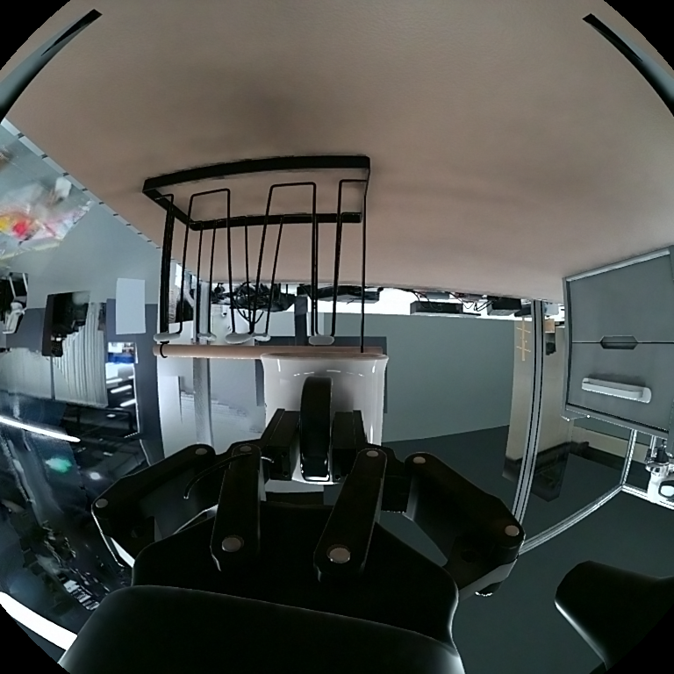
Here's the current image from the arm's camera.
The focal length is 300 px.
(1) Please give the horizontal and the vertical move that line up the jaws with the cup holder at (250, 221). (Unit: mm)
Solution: 105 mm to the left / 178 mm up.
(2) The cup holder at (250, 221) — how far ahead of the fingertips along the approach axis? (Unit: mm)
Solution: 207 mm.
